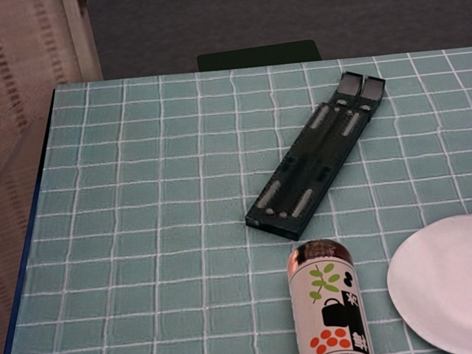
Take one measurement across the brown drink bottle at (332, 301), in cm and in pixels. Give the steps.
True span ~ 6.2 cm
Edges: (292, 307), (361, 297)
Span in the image = sqrt((361 - 292)**2 + (307 - 297)**2) = 70 px
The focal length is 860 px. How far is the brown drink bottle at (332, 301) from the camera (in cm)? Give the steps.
Depth = focal length * true span / span in the image = 860 * 6.2 / 70 = 76.2 cm
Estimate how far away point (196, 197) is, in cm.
93.4
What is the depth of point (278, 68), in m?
1.11
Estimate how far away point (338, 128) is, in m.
0.99
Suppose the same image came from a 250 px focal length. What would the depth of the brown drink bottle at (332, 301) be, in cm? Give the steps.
Depth = focal length * true span / span in the image = 250 * 6.2 / 70 = 22.1 cm
